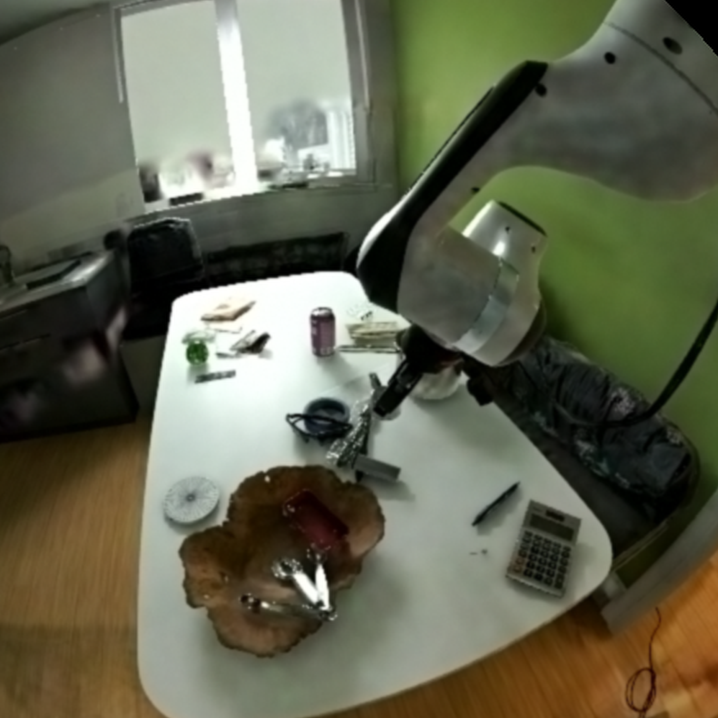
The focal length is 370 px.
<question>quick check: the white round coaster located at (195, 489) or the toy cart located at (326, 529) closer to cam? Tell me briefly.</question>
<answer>The toy cart is closest.</answer>
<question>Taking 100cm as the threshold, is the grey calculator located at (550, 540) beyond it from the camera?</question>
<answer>No.</answer>
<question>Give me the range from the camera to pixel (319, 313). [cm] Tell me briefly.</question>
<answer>94.1cm or so.</answer>
